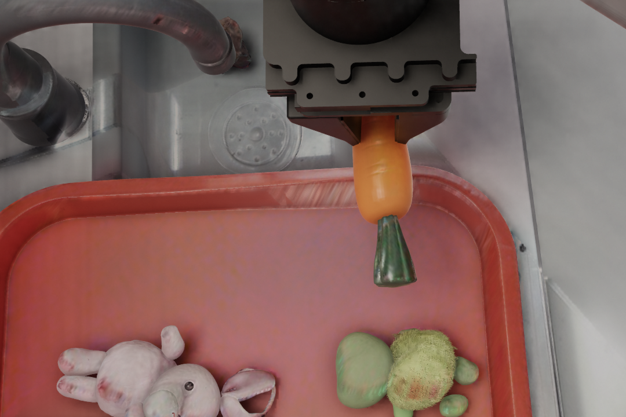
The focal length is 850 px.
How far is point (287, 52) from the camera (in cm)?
32.1
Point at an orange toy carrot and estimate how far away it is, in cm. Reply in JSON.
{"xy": [380, 173], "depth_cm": 38.8}
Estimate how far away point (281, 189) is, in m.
0.478
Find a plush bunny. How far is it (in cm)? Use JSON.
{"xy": [182, 392], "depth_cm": 42.8}
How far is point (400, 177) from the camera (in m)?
0.390
